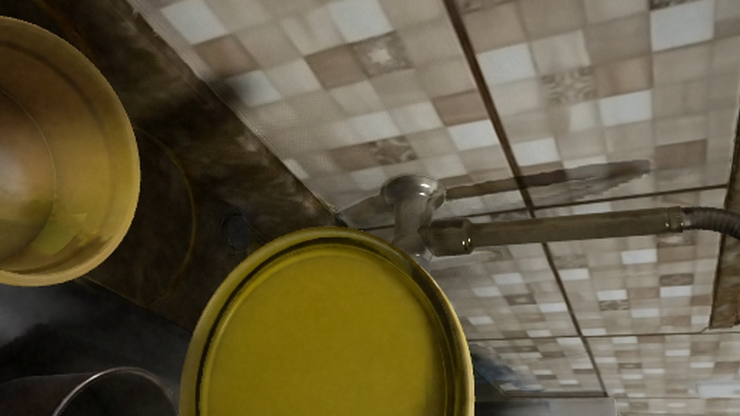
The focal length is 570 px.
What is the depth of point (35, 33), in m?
0.250
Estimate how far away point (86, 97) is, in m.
0.286
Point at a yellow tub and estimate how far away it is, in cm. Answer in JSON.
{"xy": [45, 113], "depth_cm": 29.4}
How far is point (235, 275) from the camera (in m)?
0.231
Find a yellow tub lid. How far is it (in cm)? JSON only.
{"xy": [309, 380], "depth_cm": 20.7}
